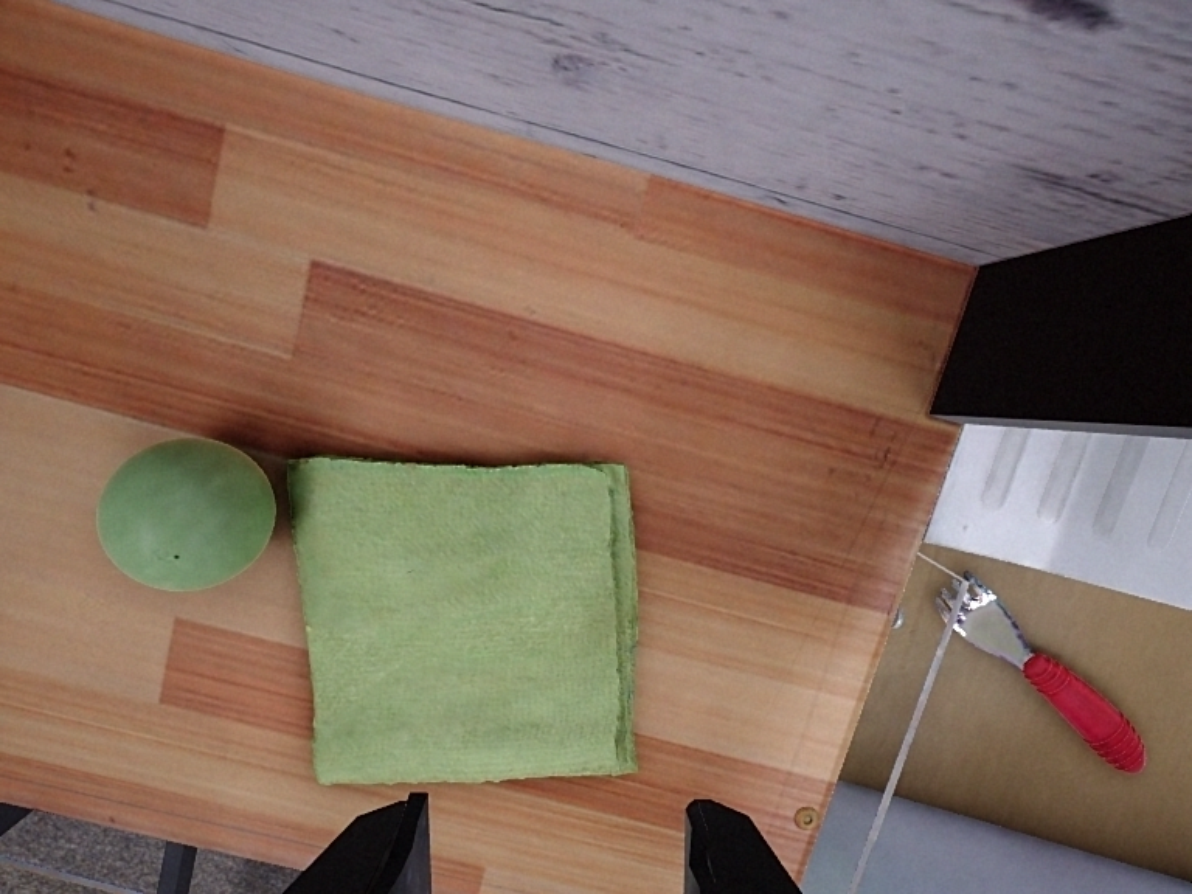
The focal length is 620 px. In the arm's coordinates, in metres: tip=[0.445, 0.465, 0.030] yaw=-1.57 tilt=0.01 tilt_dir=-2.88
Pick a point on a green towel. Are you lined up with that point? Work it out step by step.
Green towel: at (440, 666)
Where the gripper would land: (570, 667)
Error right in the picture ≈ -0.040 m
Error up in the picture ≈ 0.001 m
Picture right, in the arm's axes = (cos(yaw), sin(yaw)) = (cos(-1.57), sin(-1.57)) = (0.001, -1.000)
Picture up, in the arm's axes = (-sin(yaw), cos(yaw)) = (1.000, 0.001)
Move = error right × picture right + error up × picture up = -0.040 × (0.001, -1.000) + 0.001 × (1.000, 0.001) = (0.001, 0.040) m
Goal = tip + move = (0.445, 0.465) + (0.001, 0.040) = (0.446, 0.505) m
Length of the move = √(0.001² + 0.040²) = 0.040 m
Lined up (within 0.02 m)? 0.040 ≥ 0.02, so no
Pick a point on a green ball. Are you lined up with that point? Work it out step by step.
Green ball: at (214, 534)
Where the gripper would land: (570, 667)
Error right in the picture ≈ -0.088 m
Error up in the picture ≈ 0.051 m
Picture right, in the arm's axes = (cos(yaw), sin(yaw)) = (cos(-1.57), sin(-1.57)) = (0.001, -1.000)
Picture up, in the arm's axes = (-sin(yaw), cos(yaw)) = (1.000, 0.001)
Move = error right × picture right + error up × picture up = -0.088 × (0.001, -1.000) + 0.051 × (1.000, 0.001) = (0.051, 0.088) m
Goal = tip + move = (0.445, 0.465) + (0.051, 0.088) = (0.496, 0.553) m
Length of the move = √(0.051² + 0.088²) = 0.102 m
Lined up (within 0.02 m)? 0.102 ≥ 0.02, so no
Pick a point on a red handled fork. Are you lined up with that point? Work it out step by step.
Red handled fork: at (1122, 739)
Where the gripper would land: (570, 667)
Error right in the picture ≈ 0.260 m
Error up in the picture ≈ -0.087 m
Picture right, in the arm's axes = (cos(yaw), sin(yaw)) = (cos(-1.57), sin(-1.57)) = (0.001, -1.000)
Picture up, in the arm's axes = (-sin(yaw), cos(yaw)) = (1.000, 0.001)
Move = error right × picture right + error up × picture up = 0.260 × (0.001, -1.000) + (-0.087) × (1.000, 0.001) = (-0.087, -0.260) m
Goal = tip + move = (0.445, 0.465) + (-0.087, -0.260) = (0.358, 0.205) m
Length of the move = √((-0.087)² + (-0.260)²) = 0.274 m
Lined up (within 0.02 m)? 0.274 ≥ 0.02, so no
